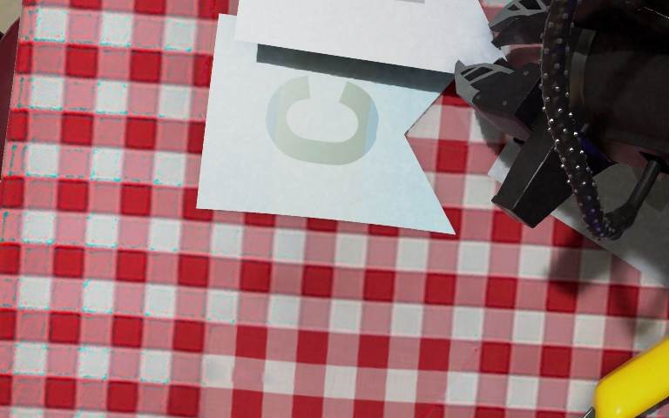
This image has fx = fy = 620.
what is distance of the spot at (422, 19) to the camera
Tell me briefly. The range from the camera to the spot at (422, 19) is 13.4 inches.
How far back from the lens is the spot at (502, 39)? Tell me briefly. In this image, the depth of the spot at (502, 39) is roughly 13.0 inches.
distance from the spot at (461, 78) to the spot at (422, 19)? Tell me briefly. distance from the spot at (461, 78) to the spot at (422, 19) is roughly 1.8 inches
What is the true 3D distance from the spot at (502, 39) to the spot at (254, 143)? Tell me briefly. As the crow flies, the spot at (502, 39) to the spot at (254, 143) is 5.9 inches.
